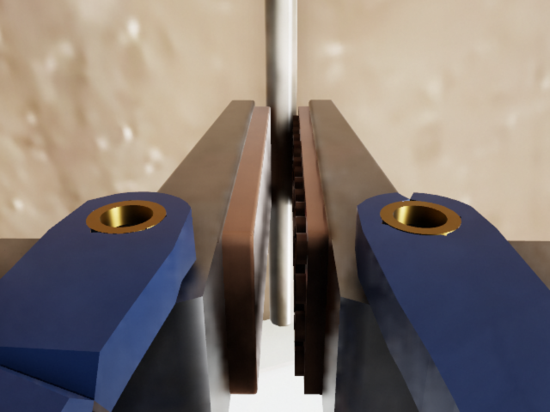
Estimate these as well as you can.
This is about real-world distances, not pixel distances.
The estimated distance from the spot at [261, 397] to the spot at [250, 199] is 10 cm.
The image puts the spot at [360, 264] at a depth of 4 cm.
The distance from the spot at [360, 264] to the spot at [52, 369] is 2 cm.
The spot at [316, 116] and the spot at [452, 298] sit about 6 cm from each other.
